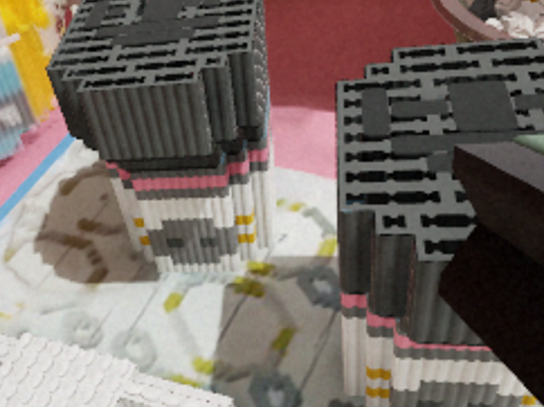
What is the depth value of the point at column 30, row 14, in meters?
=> 0.329 m
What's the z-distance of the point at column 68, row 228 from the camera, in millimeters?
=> 294 mm
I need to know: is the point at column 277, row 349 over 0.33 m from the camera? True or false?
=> false
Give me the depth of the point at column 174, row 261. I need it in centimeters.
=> 26.4 cm
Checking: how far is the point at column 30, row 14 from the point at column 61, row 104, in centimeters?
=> 15.1 cm
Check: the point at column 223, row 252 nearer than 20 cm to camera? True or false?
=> false
